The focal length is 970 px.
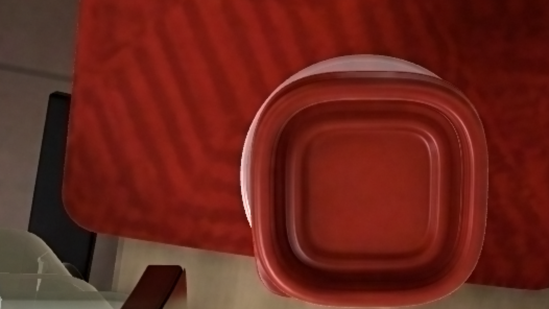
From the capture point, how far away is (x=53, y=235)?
1197 millimetres

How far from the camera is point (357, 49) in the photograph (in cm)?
33.4

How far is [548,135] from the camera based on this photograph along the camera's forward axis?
337mm

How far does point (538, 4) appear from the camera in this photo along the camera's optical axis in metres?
0.329

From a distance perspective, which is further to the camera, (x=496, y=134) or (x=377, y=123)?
(x=496, y=134)

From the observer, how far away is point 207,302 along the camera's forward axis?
14.12 inches

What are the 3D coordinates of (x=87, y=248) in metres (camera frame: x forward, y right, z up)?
(1.199, -0.229, -0.116)

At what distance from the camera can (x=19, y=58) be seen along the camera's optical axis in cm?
125.6

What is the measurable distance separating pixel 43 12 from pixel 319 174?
1030 millimetres

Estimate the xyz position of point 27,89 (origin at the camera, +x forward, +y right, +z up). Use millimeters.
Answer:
(1263, -314, 82)

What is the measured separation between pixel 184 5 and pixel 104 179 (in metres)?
0.067

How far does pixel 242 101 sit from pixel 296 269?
81 millimetres

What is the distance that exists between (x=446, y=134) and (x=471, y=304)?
10.6 centimetres

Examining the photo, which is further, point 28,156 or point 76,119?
point 28,156

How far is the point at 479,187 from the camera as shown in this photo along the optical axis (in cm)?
26.8

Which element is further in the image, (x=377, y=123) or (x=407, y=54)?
(x=407, y=54)

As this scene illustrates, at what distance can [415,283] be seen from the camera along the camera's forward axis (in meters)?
0.278
